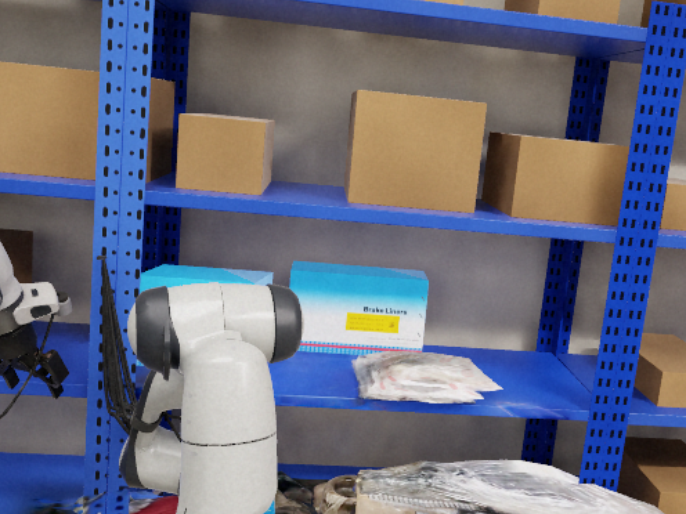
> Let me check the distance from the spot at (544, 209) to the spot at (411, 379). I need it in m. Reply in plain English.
That's roughly 0.45 meters.
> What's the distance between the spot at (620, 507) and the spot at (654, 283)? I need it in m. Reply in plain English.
About 0.69 meters apart.
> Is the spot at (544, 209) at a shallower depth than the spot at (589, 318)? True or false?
true
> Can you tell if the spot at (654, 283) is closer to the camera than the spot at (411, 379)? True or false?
false
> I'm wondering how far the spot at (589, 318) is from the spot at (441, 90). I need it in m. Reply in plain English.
Close to 0.74 meters.
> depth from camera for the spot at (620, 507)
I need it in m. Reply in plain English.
I'd say 1.50 meters.
